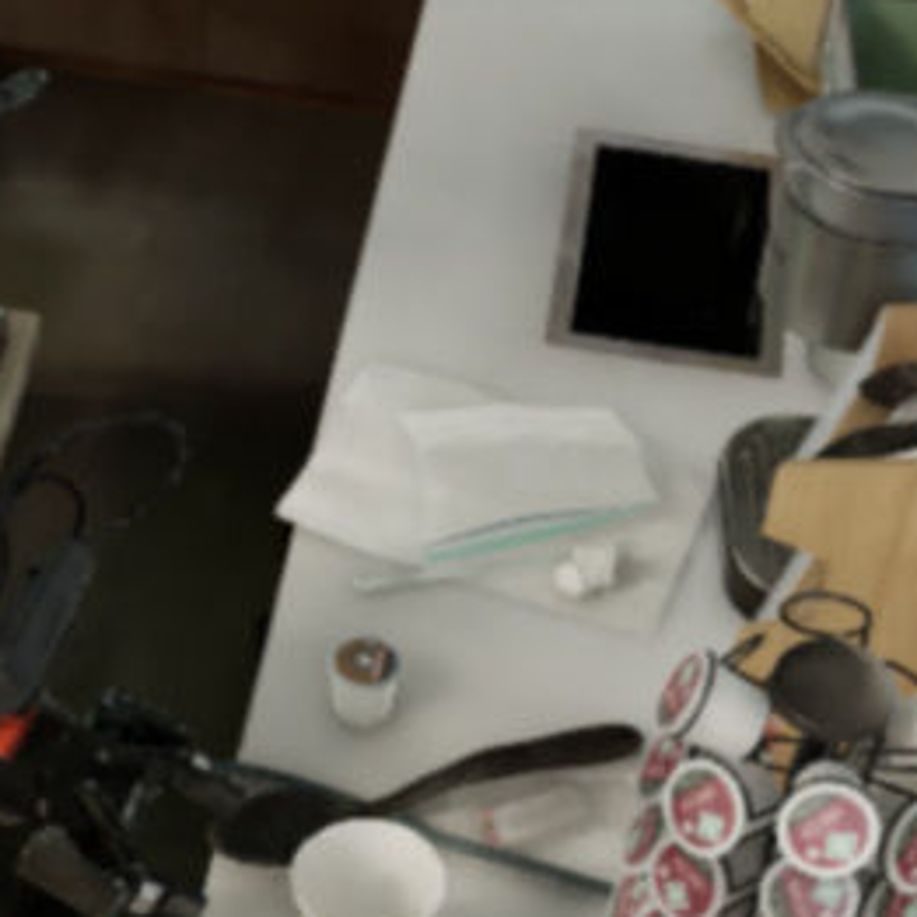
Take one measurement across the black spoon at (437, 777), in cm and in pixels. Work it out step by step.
Real span ≈ 26.7 cm
Endpoints: (217, 851), (598, 724)
Span in pixels = √((598 − 217)² + (851 − 724)²) = 402 px
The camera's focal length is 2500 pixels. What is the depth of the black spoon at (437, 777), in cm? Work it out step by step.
Distance = focal length × real span ÷ span in pixels = 2500 × 26.7 ÷ 402 = 166.0 cm
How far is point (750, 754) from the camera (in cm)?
131.7
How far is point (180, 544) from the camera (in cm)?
296.0
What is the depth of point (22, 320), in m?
2.059
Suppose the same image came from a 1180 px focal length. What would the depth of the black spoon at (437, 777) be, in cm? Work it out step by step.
Distance = focal length × real span ÷ span in pixels = 1180 × 26.7 ÷ 402 = 78.4 cm
